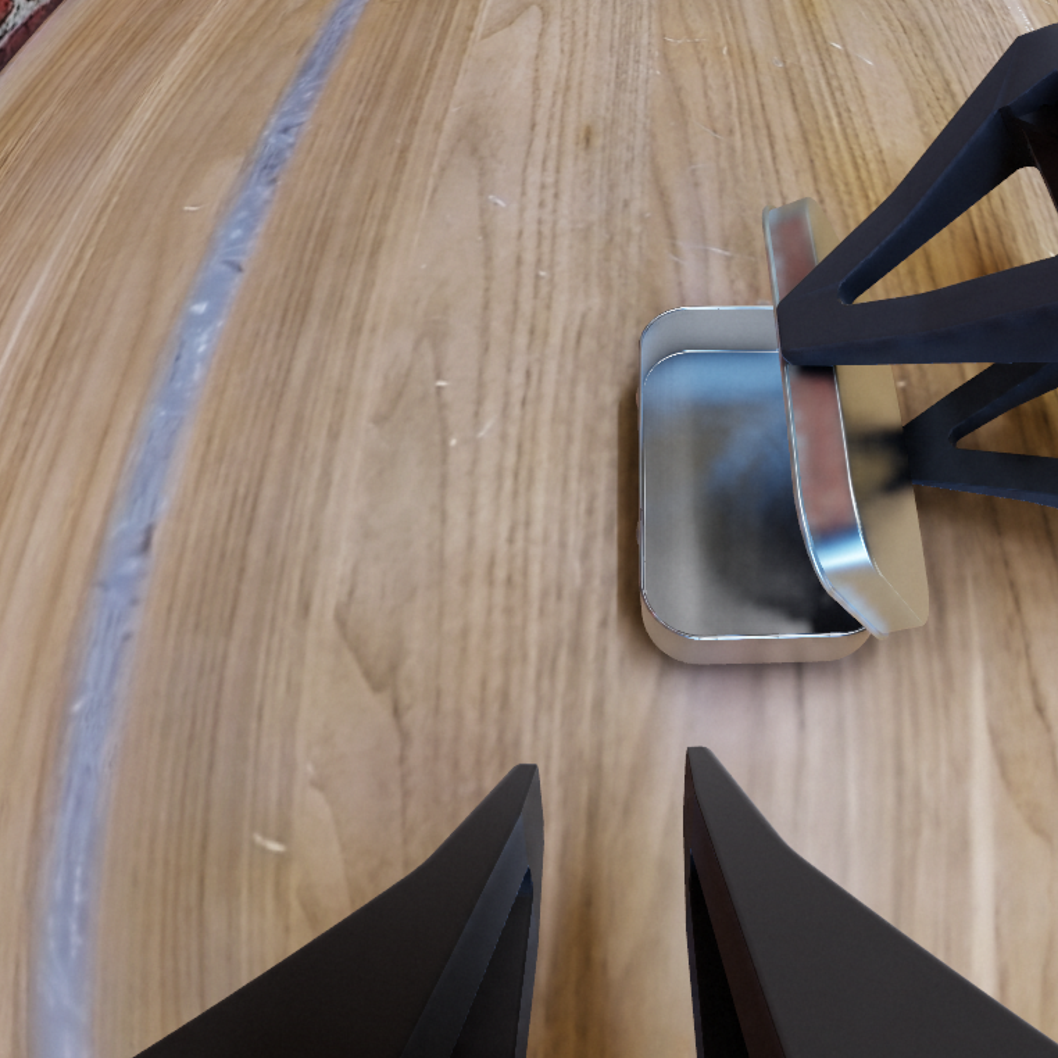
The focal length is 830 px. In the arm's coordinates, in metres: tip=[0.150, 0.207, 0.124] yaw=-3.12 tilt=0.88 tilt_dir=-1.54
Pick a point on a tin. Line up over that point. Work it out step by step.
Tin: at (782, 479)
Where the gripper would land: (627, 838)
Offset right in the picture ≈ 0.042 m
Offset up in the picture ≈ 0.093 m
Picture right, in the arm's axes = (cos(yaw), sin(yaw)) = (cos(-3.12), sin(-3.12)) = (-1.000, -0.022)
Picture up, in the arm's axes = (-sin(yaw), cos(yaw)) = (0.022, -1.000)
Move = offset right * picture right + offset up * picture up = 0.042 * (-1.000, -0.022) + 0.093 * (0.022, -1.000) = (-0.040, -0.094) m
Goal = tip + move = (0.150, 0.207) + (-0.040, -0.094) = (0.110, 0.113) m
Distance to move = sqrt((-0.040)^2 + (-0.094)^2) = 0.102 m
Lined up to begin with (within 0.02 m)? 0.102 >= 0.02, so no
